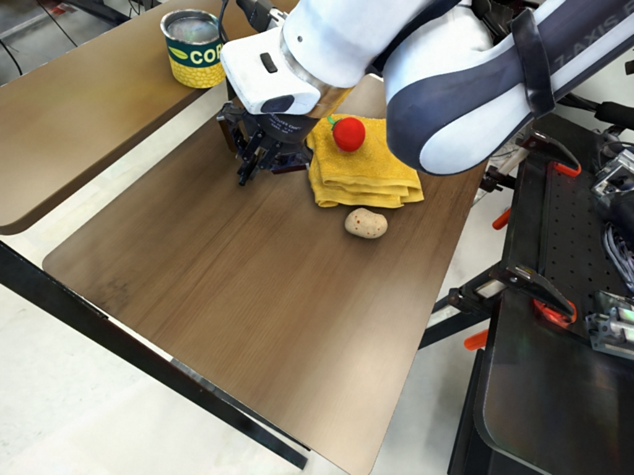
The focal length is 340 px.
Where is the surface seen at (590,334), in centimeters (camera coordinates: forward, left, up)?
(39.6, -32.4, -11.4)

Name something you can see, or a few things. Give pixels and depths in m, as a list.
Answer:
- beige potato [376, 223]: 0.470 m
- red tomato [353, 136]: 0.507 m

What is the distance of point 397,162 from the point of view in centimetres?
55.1

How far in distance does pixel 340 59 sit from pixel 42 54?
1896 mm

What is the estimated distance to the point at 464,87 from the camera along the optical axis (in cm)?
22.9

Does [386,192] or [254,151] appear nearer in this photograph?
[254,151]

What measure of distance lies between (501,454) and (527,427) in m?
0.60

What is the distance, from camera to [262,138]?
41.3cm

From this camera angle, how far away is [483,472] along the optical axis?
0.79 m

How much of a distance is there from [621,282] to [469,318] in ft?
0.91

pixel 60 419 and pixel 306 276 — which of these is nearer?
pixel 306 276

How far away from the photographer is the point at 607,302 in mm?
404

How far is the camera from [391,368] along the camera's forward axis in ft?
1.35

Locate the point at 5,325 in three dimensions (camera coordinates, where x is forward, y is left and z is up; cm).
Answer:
(97.3, 90.5, -25.4)

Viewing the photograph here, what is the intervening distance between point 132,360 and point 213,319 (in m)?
0.18

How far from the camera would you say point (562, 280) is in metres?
0.43

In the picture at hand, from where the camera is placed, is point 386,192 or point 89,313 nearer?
point 89,313

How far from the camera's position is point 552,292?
378mm
